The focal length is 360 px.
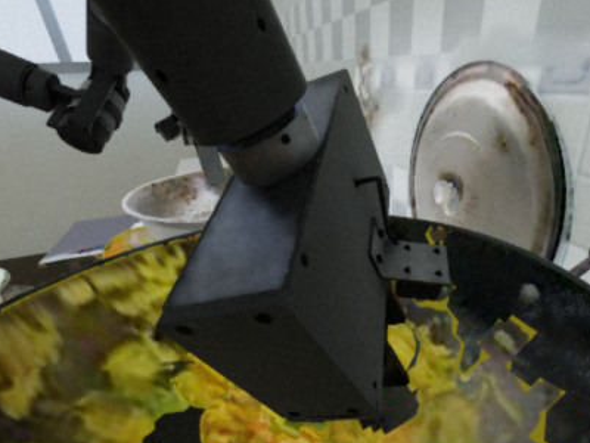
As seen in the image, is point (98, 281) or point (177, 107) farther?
point (98, 281)

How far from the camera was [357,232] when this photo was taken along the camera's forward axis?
158mm

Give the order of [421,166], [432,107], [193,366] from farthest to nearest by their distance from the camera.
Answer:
[421,166] > [432,107] > [193,366]

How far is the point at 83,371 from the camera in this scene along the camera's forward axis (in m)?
0.253

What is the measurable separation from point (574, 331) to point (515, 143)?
30.6 centimetres

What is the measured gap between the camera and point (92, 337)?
27.2 centimetres

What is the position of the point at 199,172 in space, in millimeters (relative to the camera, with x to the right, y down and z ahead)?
(-120, -62, 549)

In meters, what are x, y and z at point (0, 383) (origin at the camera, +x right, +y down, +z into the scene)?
(-0.162, 0.095, 0.231)

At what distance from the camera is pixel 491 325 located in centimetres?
21.0

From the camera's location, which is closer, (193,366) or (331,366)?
(331,366)

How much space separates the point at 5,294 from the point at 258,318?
5.943 feet

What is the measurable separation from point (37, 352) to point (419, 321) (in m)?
0.253

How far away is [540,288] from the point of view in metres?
0.195

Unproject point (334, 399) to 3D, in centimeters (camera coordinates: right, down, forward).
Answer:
(1.6, 6.7, 12.6)

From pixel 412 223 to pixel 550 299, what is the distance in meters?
0.129

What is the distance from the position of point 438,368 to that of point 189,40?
220 millimetres

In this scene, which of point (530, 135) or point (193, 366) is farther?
point (530, 135)

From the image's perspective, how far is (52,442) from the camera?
0.214 meters

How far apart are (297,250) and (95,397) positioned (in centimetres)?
21.2

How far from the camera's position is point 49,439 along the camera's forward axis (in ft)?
0.705

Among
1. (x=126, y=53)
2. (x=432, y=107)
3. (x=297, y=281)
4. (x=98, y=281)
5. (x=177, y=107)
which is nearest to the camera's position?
(x=297, y=281)

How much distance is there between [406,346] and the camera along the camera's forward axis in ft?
0.762

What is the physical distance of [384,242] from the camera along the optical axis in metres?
0.189
